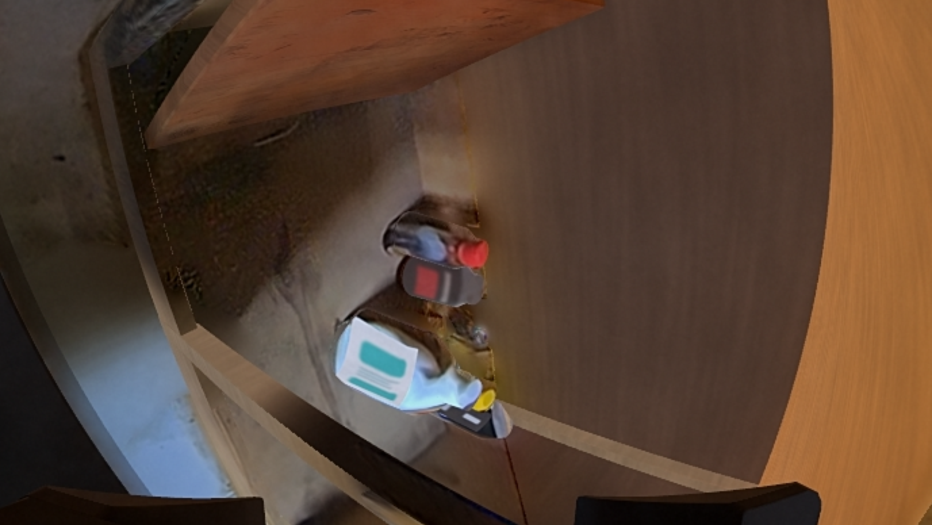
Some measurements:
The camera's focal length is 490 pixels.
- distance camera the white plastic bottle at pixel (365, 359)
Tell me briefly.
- Close to 63cm.
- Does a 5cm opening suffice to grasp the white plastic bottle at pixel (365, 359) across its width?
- no
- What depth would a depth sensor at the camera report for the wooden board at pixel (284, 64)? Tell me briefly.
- 36cm.
